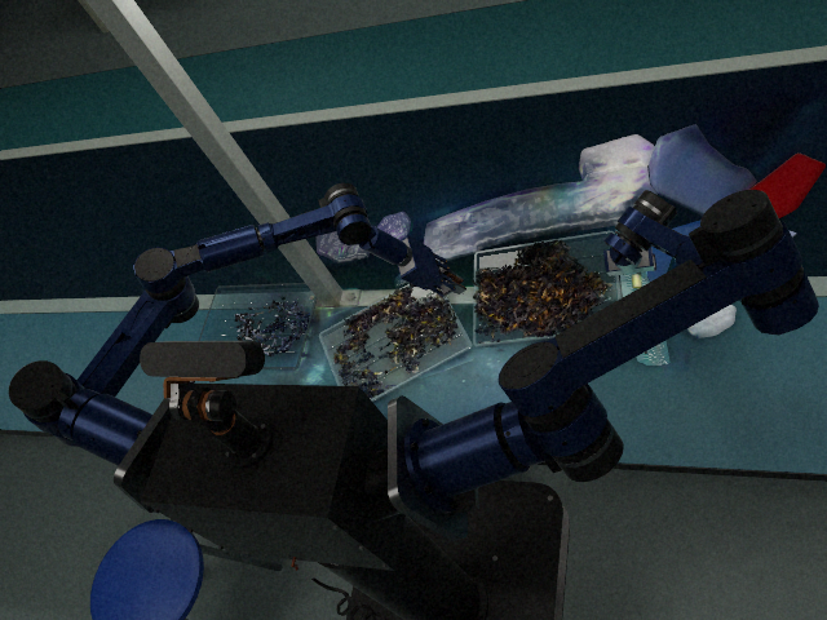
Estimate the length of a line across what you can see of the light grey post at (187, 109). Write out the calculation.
Physical span: about 6.0 cm
Endpoints: (177, 118), (204, 97)
Span in the image = sqrt((204 - 177)^2 + (118 - 97)^2) = 34 px
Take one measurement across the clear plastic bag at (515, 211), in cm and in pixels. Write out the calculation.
Physical span: about 53.9 cm
Endpoints: (423, 239), (648, 172)
Span in the image = sqrt((648 - 423)^2 + (239 - 172)^2) = 235 px
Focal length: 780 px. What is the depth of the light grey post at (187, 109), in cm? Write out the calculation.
Distance from the camera = focal length * physical span / span in the image = 780 * 6.0 / 34 = 137.6 cm
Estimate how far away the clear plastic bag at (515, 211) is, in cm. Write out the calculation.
Distance from the camera = focal length * physical span / span in the image = 780 * 53.9 / 235 = 178.9 cm
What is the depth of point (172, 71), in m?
1.317
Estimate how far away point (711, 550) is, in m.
2.018
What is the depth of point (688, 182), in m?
1.725
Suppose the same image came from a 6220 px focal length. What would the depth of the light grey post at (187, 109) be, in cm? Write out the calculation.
Distance from the camera = focal length * physical span / span in the image = 6220 * 6.0 / 34 = 1097.6 cm
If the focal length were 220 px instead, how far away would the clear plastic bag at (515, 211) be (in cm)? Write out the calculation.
Distance from the camera = focal length * physical span / span in the image = 220 * 53.9 / 235 = 50.5 cm
